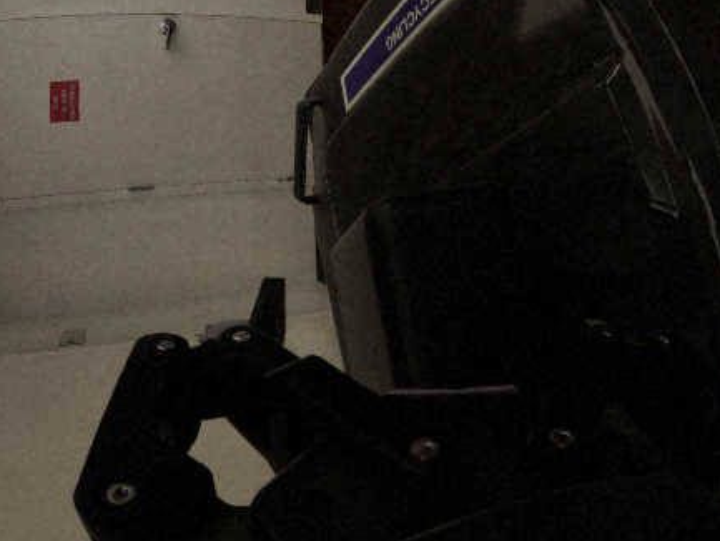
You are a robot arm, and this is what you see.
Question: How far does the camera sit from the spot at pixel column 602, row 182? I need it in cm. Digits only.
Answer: 15.1

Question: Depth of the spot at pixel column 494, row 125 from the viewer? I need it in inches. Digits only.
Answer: 7.7

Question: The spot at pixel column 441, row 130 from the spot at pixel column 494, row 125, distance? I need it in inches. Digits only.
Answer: 1.5

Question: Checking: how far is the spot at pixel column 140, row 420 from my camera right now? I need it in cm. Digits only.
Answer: 8.0

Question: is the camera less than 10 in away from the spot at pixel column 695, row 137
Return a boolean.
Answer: true

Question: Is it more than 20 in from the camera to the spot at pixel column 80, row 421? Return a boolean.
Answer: true

